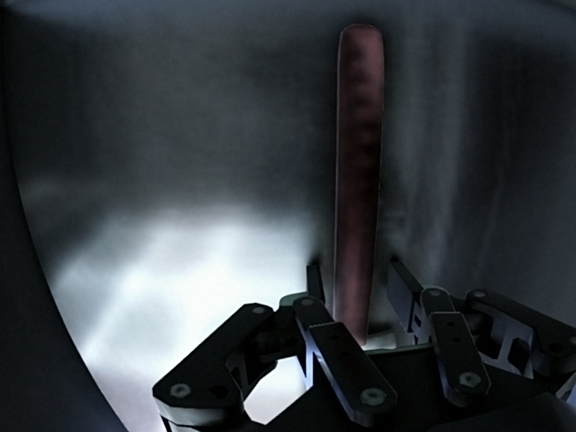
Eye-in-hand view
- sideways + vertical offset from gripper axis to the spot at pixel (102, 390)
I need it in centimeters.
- 20.0cm to the left / 13.2cm down
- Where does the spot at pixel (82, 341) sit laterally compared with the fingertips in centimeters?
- 19.2cm to the left
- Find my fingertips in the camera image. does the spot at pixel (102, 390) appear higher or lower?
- lower
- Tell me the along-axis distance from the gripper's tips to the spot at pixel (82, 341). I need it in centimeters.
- 1.2cm
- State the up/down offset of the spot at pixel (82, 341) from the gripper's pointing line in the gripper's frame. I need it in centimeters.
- 6.9cm down
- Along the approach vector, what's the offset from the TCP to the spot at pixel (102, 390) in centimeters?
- 2.3cm
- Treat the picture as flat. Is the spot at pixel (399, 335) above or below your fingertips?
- below
